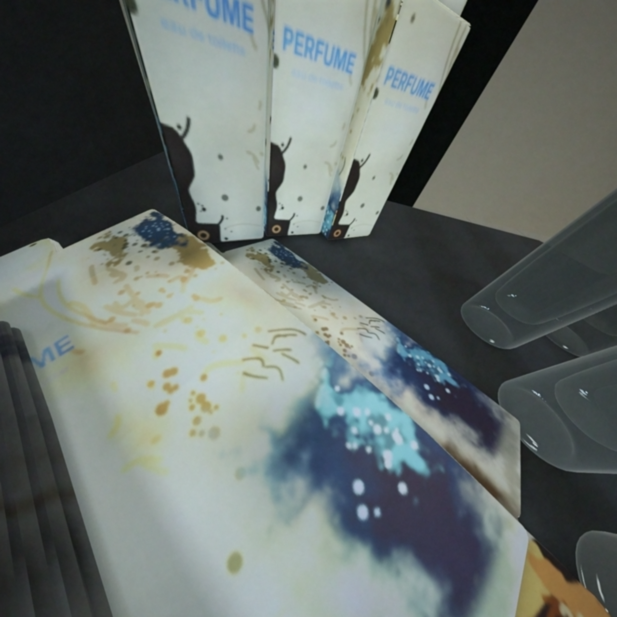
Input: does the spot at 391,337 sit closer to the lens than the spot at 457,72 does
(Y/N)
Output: Y
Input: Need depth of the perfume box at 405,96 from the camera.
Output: 0.081 m
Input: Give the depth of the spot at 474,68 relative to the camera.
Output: 0.220 m
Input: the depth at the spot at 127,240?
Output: 0.064 m
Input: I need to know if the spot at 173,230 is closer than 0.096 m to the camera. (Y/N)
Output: Y
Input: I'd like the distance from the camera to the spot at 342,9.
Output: 0.062 m
